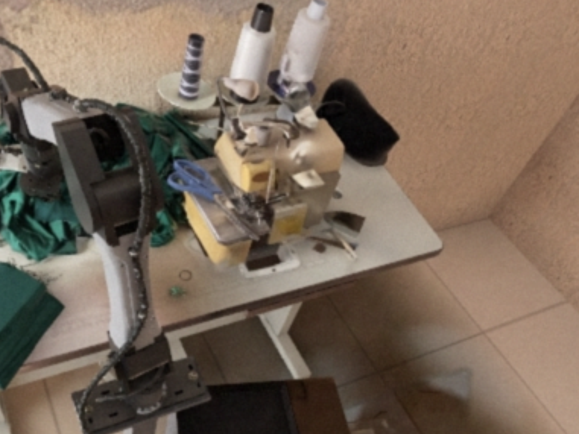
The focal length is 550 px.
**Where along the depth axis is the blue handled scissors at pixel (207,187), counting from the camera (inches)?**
42.3 in, roughly.

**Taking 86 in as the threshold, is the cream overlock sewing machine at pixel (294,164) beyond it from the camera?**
no

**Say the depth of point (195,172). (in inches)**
It's 44.2 in away.

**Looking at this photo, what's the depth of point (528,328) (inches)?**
It's about 86.3 in away.

